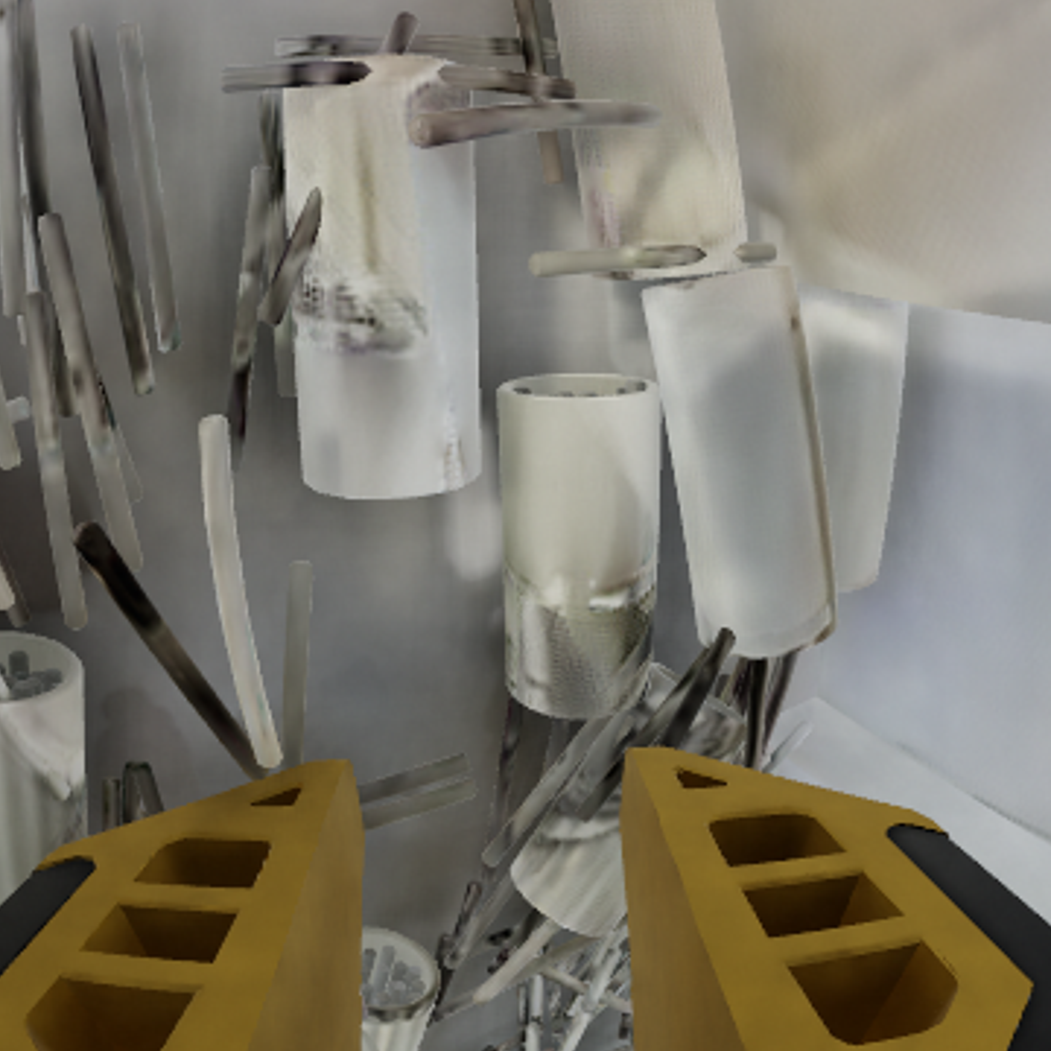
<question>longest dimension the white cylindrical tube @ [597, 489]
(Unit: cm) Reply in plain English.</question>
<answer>Around 4.5 cm, longest side.</answer>
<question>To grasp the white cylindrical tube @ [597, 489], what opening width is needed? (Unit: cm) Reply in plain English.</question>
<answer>Somewhere near 1.9 cm.</answer>
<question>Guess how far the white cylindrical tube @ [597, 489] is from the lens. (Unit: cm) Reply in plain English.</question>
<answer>9.4 cm from the camera.</answer>
